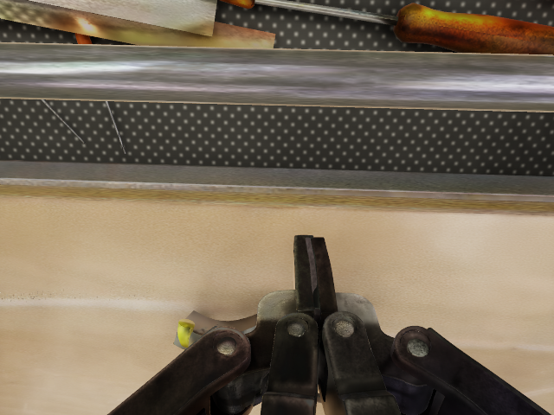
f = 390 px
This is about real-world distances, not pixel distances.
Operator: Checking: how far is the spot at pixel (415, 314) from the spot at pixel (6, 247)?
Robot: ~20.2 centimetres
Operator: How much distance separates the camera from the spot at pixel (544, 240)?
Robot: ~17.9 centimetres
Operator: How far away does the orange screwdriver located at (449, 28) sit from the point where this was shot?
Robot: ~23.9 centimetres
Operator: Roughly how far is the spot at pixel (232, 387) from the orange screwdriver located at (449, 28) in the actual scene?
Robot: ~24.0 centimetres
